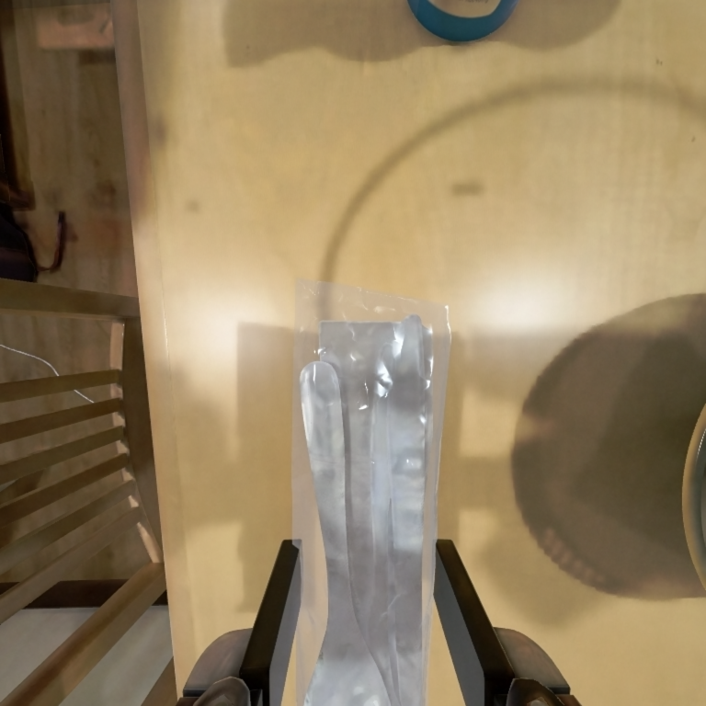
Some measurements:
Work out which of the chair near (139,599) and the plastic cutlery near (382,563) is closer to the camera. It's the plastic cutlery.
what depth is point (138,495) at 15.4 in from the camera.
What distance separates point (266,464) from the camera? Close to 6.6 in.
